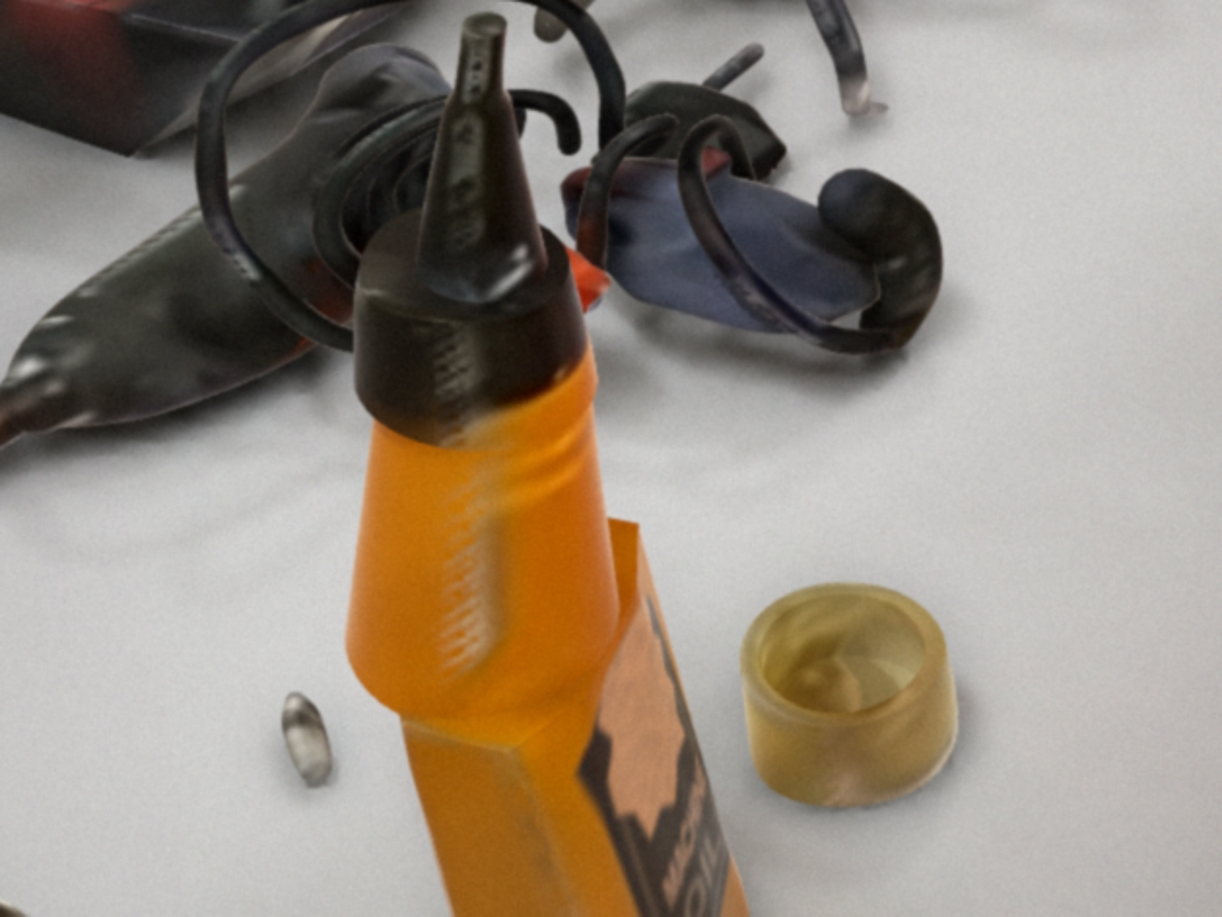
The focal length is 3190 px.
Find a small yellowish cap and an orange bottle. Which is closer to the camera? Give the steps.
Small yellowish cap: pixel (851, 723), depth: about 45.7 cm
Orange bottle: pixel (568, 636), depth: about 39.6 cm
Depths: 39.6 < 45.7
Answer: orange bottle
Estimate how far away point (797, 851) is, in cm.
46.3
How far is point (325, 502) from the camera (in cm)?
53.8
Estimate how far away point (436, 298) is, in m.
0.371
